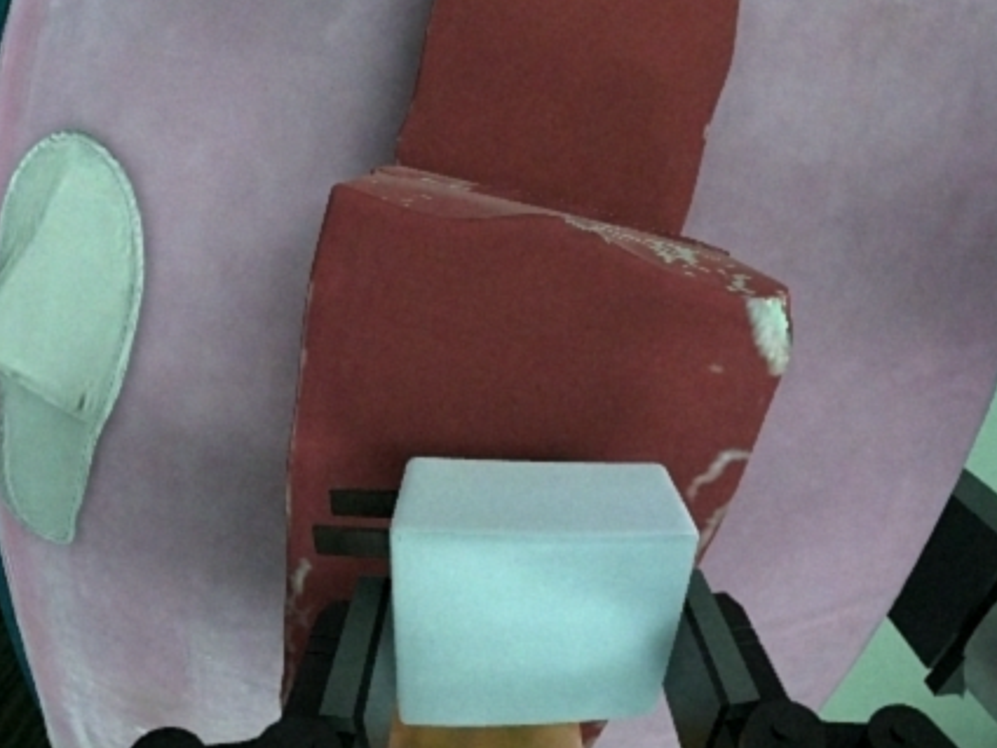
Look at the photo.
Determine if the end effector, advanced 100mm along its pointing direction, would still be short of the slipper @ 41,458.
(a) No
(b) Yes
b
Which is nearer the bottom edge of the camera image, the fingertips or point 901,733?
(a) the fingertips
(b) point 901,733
b
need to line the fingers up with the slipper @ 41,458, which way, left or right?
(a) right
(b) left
b
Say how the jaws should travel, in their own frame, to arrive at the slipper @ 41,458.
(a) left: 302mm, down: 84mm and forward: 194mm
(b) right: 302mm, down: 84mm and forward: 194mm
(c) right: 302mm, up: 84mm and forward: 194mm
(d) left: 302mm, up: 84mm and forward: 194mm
a
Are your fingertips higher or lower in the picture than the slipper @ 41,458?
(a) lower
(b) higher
a
